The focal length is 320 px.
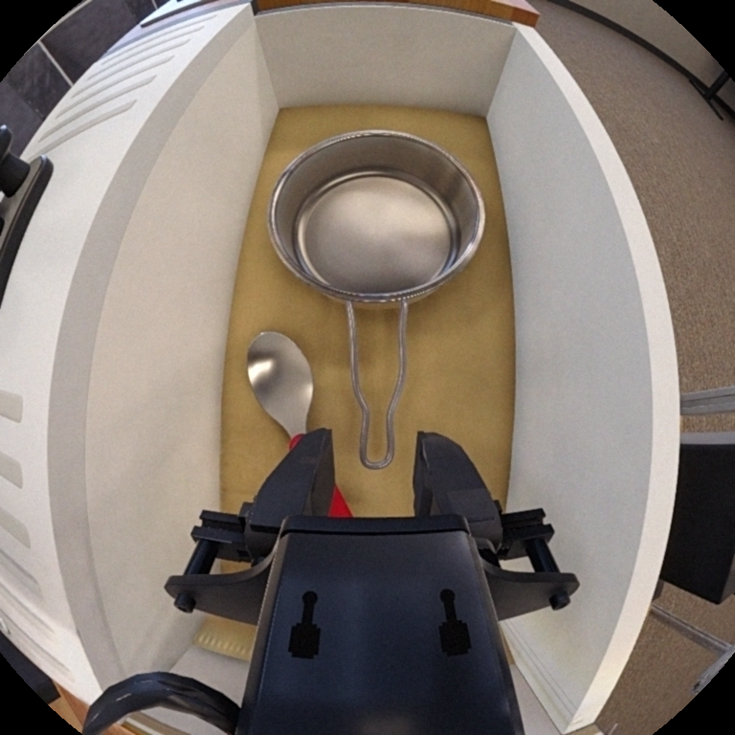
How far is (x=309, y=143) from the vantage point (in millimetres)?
165

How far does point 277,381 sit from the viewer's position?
0.149 m

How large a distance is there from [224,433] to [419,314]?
0.114 meters

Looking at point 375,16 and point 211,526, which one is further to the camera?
point 375,16

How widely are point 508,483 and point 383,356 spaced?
0.296ft

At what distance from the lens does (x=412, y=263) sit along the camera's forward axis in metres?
0.153

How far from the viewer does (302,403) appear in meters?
0.146

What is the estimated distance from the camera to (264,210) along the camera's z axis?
159mm

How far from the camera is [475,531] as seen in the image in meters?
0.063

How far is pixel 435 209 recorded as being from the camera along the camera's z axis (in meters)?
0.156

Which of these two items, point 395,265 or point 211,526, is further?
point 395,265

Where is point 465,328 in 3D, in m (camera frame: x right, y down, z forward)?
(0.048, -0.019, 0.151)

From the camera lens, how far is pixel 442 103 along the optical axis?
0.162 m

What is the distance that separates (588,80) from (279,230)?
5.827 feet

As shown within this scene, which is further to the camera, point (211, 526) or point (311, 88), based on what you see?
point (311, 88)

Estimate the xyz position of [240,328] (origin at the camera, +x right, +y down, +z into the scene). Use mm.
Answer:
(-64, -20, 153)
